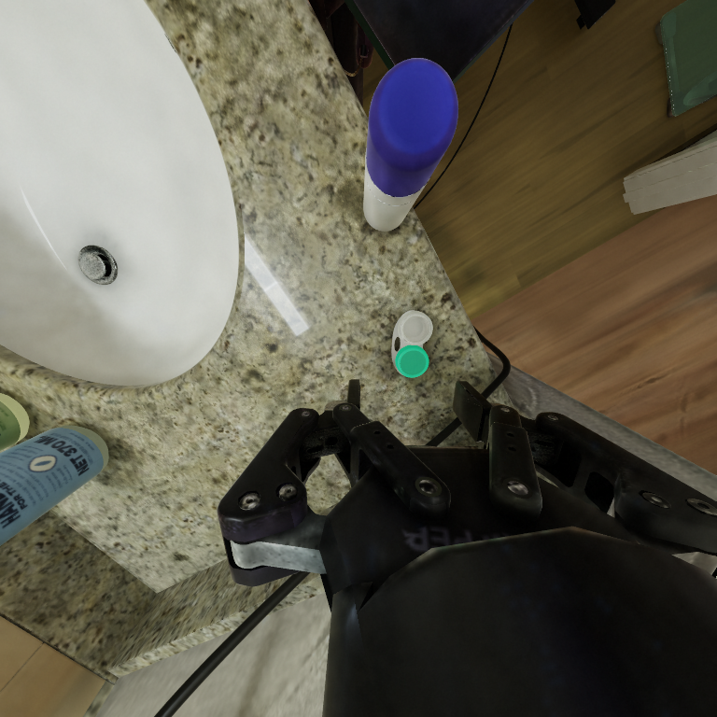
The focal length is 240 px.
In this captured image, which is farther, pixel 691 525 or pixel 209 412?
pixel 209 412

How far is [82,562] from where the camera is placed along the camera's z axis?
312 millimetres

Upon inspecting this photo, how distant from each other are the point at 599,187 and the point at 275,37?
1290mm

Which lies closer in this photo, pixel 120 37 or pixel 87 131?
pixel 120 37

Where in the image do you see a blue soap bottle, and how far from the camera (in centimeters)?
[40, 474], 21.8 centimeters

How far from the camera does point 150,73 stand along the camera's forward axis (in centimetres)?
25.2

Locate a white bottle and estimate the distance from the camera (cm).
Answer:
(381,209), 15.6 cm

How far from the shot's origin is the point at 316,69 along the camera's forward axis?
0.593 ft

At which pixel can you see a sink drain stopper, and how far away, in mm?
(89,268), 362 mm

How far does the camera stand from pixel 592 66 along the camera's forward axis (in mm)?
819

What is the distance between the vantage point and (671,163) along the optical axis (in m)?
0.770

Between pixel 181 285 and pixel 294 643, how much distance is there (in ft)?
1.451

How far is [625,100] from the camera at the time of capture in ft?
2.770

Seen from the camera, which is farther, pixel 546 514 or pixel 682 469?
pixel 682 469

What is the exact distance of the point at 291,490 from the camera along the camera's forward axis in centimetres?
7.0

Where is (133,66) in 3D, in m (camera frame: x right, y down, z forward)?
(-0.233, -0.303, 0.254)

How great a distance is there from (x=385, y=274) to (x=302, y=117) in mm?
134

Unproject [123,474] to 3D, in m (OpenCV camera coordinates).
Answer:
(-0.281, 0.139, 0.293)

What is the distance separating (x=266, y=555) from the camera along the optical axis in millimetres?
67

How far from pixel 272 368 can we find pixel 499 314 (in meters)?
1.107

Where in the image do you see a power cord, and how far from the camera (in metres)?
(174, 708), 0.126 metres
